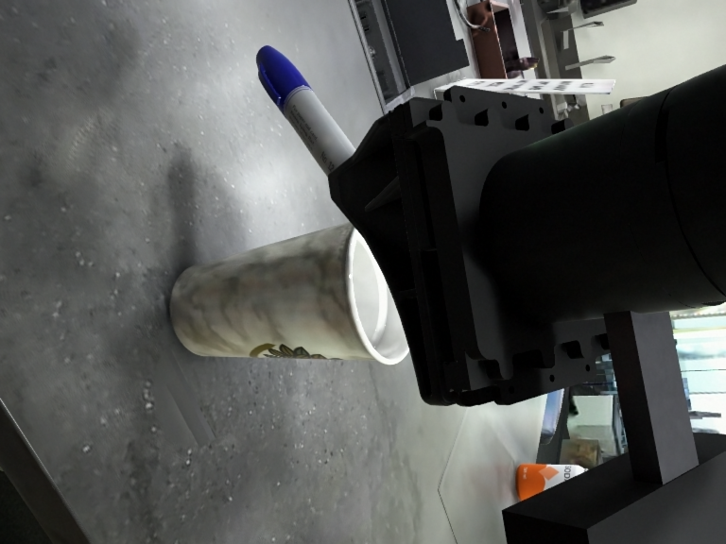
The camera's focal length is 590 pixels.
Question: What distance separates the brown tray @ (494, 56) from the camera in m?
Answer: 1.174 m

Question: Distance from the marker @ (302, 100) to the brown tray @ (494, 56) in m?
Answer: 0.991 m

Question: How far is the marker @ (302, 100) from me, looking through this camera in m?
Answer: 0.294 m

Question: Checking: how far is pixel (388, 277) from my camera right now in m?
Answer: 0.214 m

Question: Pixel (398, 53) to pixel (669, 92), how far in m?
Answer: 0.727 m

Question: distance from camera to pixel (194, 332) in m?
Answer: 0.380 m

